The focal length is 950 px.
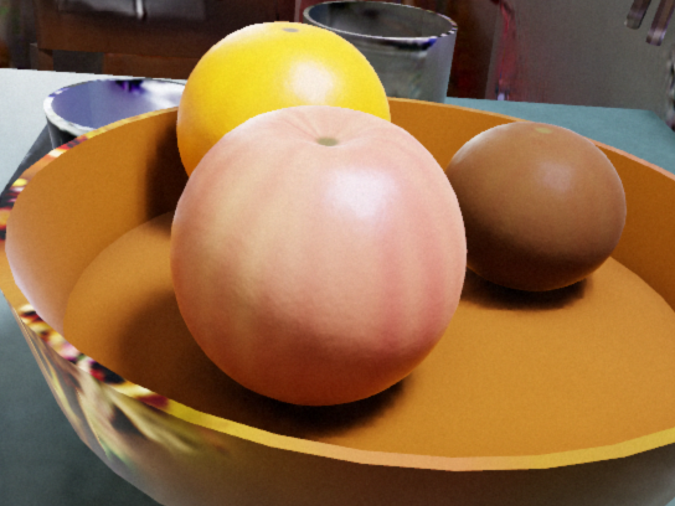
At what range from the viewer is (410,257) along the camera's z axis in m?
0.228

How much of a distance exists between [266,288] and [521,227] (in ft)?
0.345

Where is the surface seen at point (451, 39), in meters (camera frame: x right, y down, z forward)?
(0.070, -0.132, 0.579)

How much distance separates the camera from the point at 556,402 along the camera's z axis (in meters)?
0.271

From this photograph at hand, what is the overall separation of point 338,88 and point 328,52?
14 millimetres

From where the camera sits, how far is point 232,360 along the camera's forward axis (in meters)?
0.239

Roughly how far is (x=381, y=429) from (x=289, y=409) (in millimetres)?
25

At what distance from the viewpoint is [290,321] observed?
224 mm

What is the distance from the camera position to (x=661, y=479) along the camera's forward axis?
0.219m

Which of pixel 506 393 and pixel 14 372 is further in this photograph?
pixel 14 372

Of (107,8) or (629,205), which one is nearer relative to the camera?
(629,205)

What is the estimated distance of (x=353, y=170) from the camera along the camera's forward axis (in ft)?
0.747

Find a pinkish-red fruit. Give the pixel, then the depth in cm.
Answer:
(362, 215), 22.4 cm

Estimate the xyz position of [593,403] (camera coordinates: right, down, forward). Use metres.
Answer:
(0.073, 0.043, 0.272)

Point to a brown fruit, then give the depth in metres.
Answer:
(575, 205), 0.296 metres

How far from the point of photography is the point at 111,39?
1.314 m

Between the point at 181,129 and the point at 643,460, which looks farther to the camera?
the point at 181,129

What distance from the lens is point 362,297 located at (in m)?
0.224

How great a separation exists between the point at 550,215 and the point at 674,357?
0.194 feet
